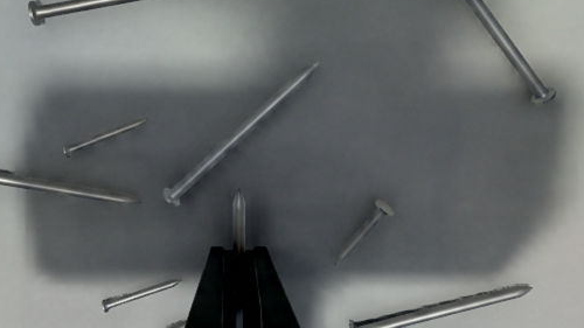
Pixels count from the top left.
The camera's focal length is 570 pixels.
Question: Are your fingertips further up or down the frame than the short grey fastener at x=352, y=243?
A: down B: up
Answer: A

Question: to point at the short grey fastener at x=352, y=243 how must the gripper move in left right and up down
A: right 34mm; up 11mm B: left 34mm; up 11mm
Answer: A

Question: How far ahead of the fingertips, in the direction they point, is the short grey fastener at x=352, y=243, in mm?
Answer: 5mm

